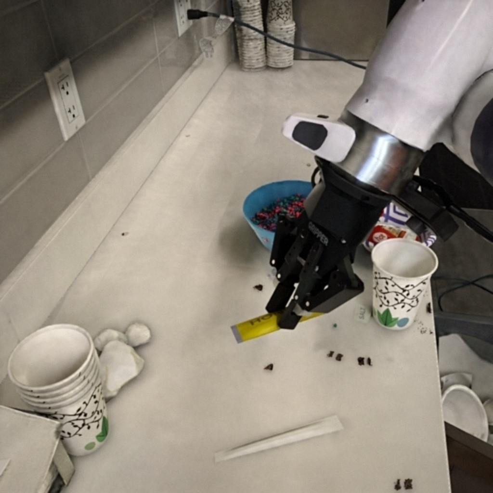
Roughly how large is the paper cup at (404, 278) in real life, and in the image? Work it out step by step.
Physical span ≈ 13.2 cm
Opposite edges: (404, 238), (404, 328)
Span in pixels = 328 - 238 = 90 px
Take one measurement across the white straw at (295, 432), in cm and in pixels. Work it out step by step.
Physical span ≈ 15.9 cm
Opposite edges: (214, 455), (340, 421)
Span in pixels = √((340 - 214)² + (455 - 421)²) = 131 px
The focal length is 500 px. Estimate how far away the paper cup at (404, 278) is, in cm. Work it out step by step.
Distance = focal length × physical span / span in pixels = 500 × 13.2 / 90 = 73.3 cm
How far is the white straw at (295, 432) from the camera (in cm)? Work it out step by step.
Distance = focal length × physical span / span in pixels = 500 × 15.9 / 131 = 60.7 cm
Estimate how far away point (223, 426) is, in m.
0.63
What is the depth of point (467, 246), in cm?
224.1
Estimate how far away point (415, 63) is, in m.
0.41
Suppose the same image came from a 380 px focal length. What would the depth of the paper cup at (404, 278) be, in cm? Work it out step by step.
Distance = focal length × physical span / span in pixels = 380 × 13.2 / 90 = 55.7 cm
